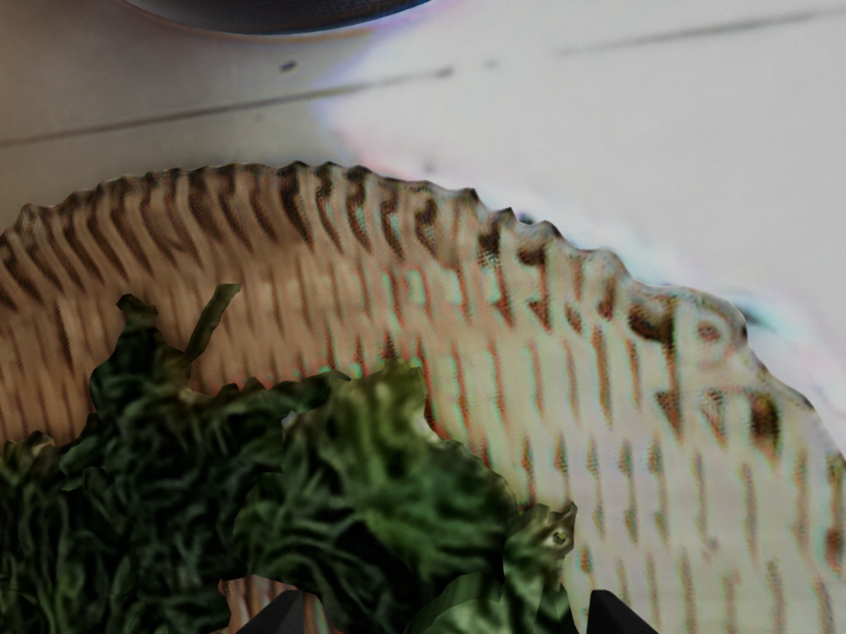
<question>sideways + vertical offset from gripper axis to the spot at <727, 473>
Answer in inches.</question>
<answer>right by 3.3, down by 0.7</answer>
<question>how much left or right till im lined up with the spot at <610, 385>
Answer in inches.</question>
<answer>right by 2.1</answer>
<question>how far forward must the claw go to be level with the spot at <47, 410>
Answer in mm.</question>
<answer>160</answer>
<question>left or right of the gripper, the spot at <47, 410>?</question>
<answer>left</answer>
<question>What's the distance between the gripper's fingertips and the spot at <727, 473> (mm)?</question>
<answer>116</answer>
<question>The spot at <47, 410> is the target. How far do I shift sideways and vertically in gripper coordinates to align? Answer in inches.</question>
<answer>left by 7.1, down by 1.6</answer>
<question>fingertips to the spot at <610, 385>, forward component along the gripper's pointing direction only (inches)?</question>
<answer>3.7</answer>
